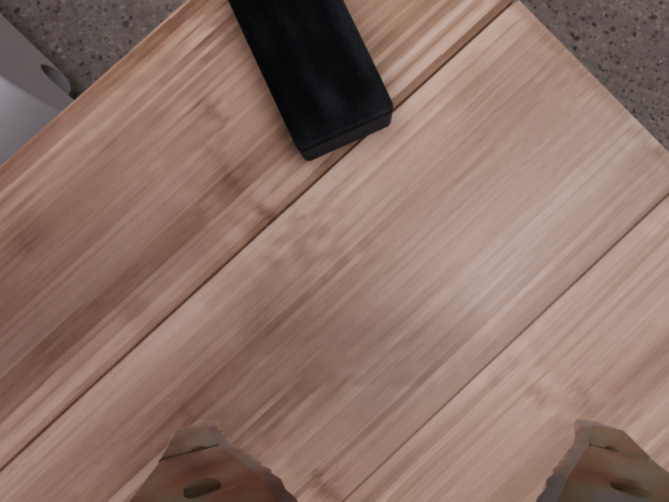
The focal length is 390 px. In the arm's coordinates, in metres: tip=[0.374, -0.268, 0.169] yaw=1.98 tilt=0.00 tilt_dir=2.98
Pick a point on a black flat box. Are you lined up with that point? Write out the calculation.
Black flat box: at (302, 35)
Where the gripper would land: (385, 369)
Gap right in the picture ≈ -0.048 m
Gap up in the picture ≈ 0.195 m
Picture right, in the arm's axes = (cos(yaw), sin(yaw)) = (cos(1.98), sin(1.98)) = (-0.398, 0.917)
Picture up, in the arm's axes = (-sin(yaw), cos(yaw)) = (-0.917, -0.398)
Move = gap right × picture right + gap up × picture up = -0.048 × (-0.398, 0.917) + 0.195 × (-0.917, -0.398) = (-0.160, -0.122) m
Goal = tip + move = (0.374, -0.268) + (-0.160, -0.122) = (0.214, -0.390) m
Length of the move = √((-0.160)² + (-0.122)²) = 0.201 m
Lined up (within 0.02 m)? 0.201 ≥ 0.02, so no
